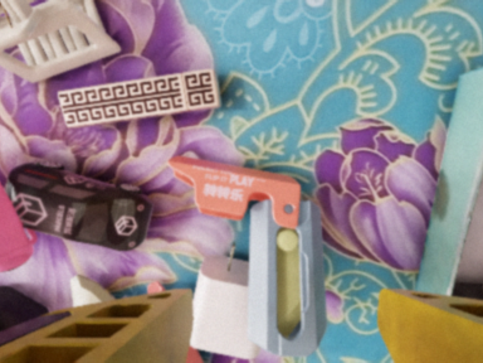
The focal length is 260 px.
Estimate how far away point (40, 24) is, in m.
0.109
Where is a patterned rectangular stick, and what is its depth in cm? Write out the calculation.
Location: (175, 98)
Opposite edges: (61, 110), (218, 87)
Apparent span = √((218 - 61)² + (110 - 87)²) = 159 px
Real span ≈ 8.0 cm
Distance = focal length × real span / apparent span = 260 × 8.0 / 159 = 13.1 cm
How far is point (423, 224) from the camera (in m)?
0.159
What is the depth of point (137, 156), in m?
0.152
